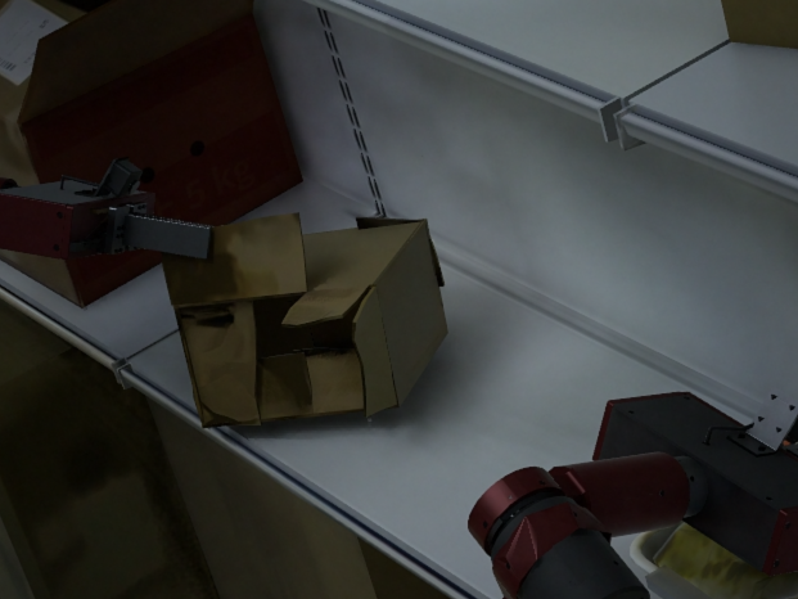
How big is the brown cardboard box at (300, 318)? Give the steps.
Actual size ~ 21.9 cm
Edges: (178, 328), (443, 308)
Size in the image = sqrt((443 - 178)**2 + (328 - 308)**2) = 266 px
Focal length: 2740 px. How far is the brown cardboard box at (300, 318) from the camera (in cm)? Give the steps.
Distance from the camera = focal length * actual size / size in the image = 2740 * 21.9 / 266 = 225.6 cm
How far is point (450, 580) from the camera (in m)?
2.017
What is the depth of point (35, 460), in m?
2.734
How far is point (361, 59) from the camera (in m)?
2.393
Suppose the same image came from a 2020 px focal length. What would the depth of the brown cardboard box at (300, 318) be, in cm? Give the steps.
Distance from the camera = focal length * actual size / size in the image = 2020 * 21.9 / 266 = 166.3 cm
